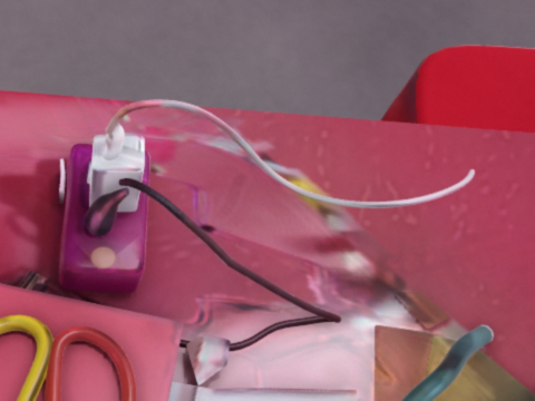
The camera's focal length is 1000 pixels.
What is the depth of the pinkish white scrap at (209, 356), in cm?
65.9
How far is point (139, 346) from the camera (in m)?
0.643
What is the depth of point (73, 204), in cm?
67.1
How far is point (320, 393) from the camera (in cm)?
64.9
